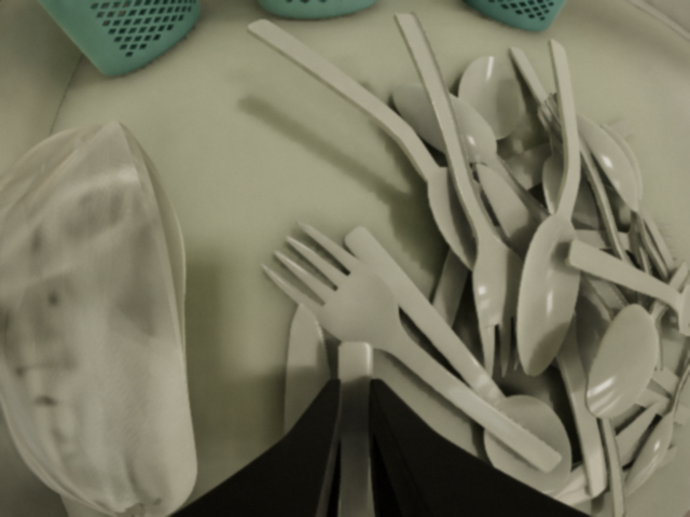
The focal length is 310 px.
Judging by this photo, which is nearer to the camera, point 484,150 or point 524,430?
point 524,430

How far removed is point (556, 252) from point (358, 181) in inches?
3.15

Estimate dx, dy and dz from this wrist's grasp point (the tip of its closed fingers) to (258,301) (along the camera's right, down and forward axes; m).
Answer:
(-0.034, -0.022, 0.032)

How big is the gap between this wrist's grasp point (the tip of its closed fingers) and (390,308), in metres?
0.03

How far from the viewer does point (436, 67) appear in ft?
0.30

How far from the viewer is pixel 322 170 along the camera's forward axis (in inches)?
4.72

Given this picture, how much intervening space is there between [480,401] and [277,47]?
0.440 ft

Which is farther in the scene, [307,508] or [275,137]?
[275,137]

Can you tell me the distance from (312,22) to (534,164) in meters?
0.14

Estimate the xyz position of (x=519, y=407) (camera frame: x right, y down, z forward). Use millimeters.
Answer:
(66, 56, 94)

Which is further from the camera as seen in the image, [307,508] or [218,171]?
[218,171]

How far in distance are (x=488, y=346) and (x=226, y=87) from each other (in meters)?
0.16

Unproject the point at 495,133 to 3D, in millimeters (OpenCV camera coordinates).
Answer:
(67, -56, 119)

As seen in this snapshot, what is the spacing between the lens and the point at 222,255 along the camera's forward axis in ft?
0.37

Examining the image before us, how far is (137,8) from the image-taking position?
99 mm

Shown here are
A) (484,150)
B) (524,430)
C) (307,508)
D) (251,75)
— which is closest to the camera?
(307,508)

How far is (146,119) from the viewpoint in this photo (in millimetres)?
129

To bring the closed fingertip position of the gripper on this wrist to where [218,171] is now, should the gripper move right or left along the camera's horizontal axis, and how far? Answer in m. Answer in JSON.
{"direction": "left", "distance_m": 0.057}

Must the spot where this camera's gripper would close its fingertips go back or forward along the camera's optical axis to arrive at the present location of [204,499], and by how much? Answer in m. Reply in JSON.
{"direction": "back", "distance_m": 0.054}

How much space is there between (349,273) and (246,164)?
0.06 meters

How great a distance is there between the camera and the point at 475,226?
0.309 feet

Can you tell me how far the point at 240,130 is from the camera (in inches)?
4.92

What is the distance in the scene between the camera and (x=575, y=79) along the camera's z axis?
0.14m

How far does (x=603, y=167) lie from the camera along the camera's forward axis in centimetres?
8.9

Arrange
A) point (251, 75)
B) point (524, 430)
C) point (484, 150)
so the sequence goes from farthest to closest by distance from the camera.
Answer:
point (251, 75) → point (484, 150) → point (524, 430)

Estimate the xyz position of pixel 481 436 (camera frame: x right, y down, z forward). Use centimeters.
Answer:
(5.2, 6.8, 9.7)

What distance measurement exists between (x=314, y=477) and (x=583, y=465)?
138 mm
